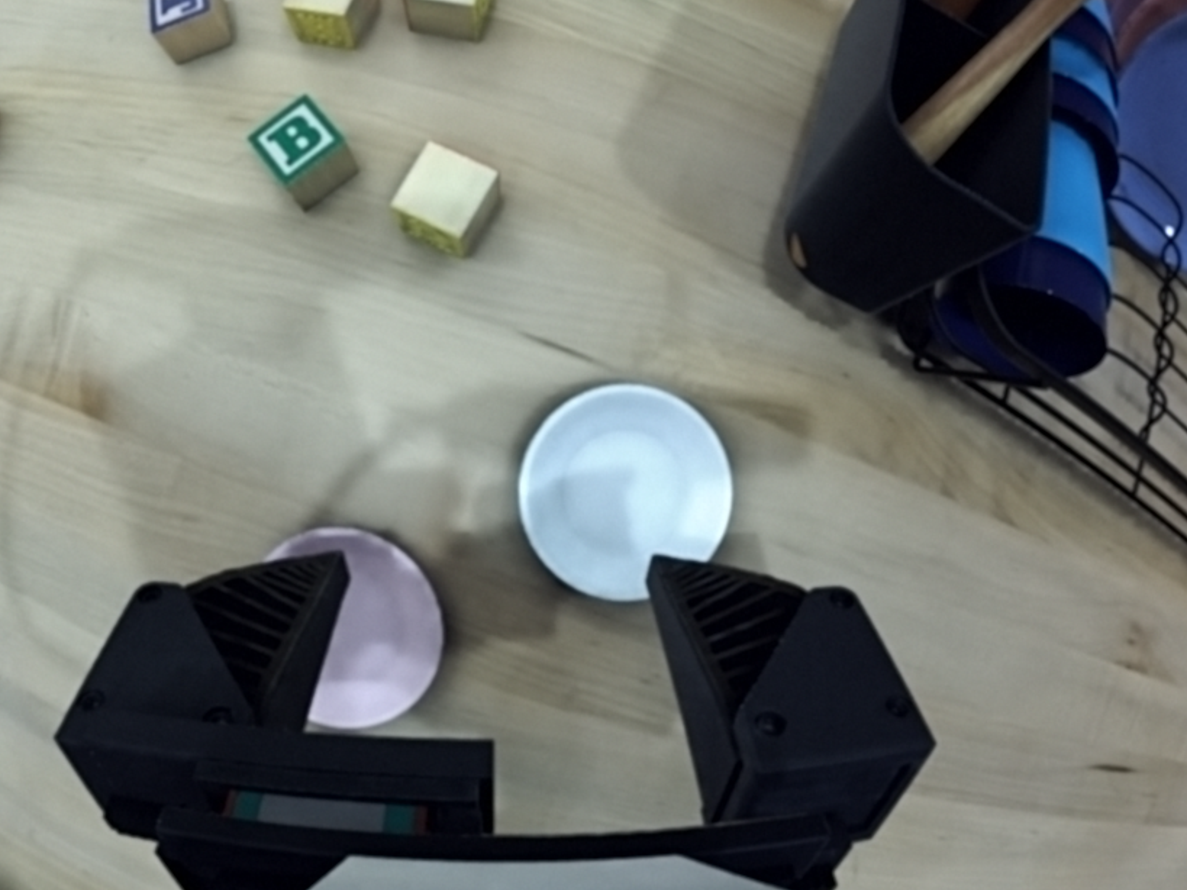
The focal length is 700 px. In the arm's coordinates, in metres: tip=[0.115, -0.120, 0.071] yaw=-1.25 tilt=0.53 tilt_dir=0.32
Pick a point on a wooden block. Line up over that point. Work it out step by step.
Wooden block: pixel (200, 16)
Spot straight below the gripper: (496, 529)
Error right in the picture ~ -0.130 m
Error up in the picture ~ 0.216 m
Picture right, in the arm's axes = (cos(yaw), sin(yaw)) = (cos(-1.25), sin(-1.25)) = (0.315, -0.949)
Picture up, in the arm's axes = (-sin(yaw), cos(yaw)) = (0.949, 0.315)
Move = error right * picture right + error up * picture up = -0.130 * (0.315, -0.949) + 0.216 * (0.949, 0.315) = (0.164, 0.191) m
Goal = tip + move = (0.115, -0.120) + (0.164, 0.191) = (0.279, 0.071) m
Length of the move = sqrt(0.164**2 + 0.191**2) = 0.252 m
Already lined up (within 0.02 m)? 0.252 >= 0.02, so no
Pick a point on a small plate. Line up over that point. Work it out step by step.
Small plate: pixel (607, 519)
Spot straight below the gripper: (496, 529)
Error right in the picture ~ 0.042 m
Error up in the picture ~ 0.005 m
Picture right, in the arm's axes = (cos(yaw), sin(yaw)) = (cos(-1.25), sin(-1.25)) = (0.315, -0.949)
Picture up, in the arm's axes = (-sin(yaw), cos(yaw)) = (0.949, 0.315)
Move = error right * picture right + error up * picture up = 0.042 * (0.315, -0.949) + 0.005 * (0.949, 0.315) = (0.018, -0.038) m
Goal = tip + move = (0.115, -0.120) + (0.018, -0.038) = (0.133, -0.158) m
Length of the move = sqrt(0.018**2 + (-0.038)**2) = 0.042 m
Already lined up (within 0.02 m)? 0.042 >= 0.02, so no
